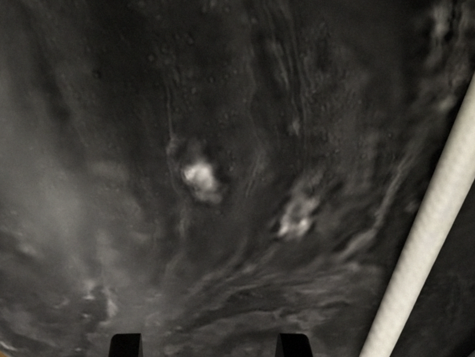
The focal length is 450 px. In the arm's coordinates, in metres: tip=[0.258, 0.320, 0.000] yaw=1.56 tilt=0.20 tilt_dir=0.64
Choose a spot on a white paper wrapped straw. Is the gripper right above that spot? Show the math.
White paper wrapped straw: pixel (442, 207)
Going straight down, the gripper lands at: (187, 245)
Offset right in the image ≈ 0.082 m
Offset up in the image ≈ 0.016 m
Image right, in the arm's axes = (cos(yaw), sin(yaw)) = (cos(1.56), sin(1.56)) = (0.011, 1.000)
Image up, in the arm's axes = (-sin(yaw), cos(yaw)) = (-1.000, 0.011)
Move = offset right × image right + offset up × image up = 0.082 × (0.011, 1.000) + 0.016 × (-1.000, 0.011) = (-0.015, 0.082) m
New position = tip + move = (0.258, 0.320) + (-0.015, 0.082) = (0.243, 0.402) m
Length of the move = √((-0.015)² + 0.082²) = 0.083 m
Lined up (within 0.02 m)? 0.083 ≥ 0.02, so no
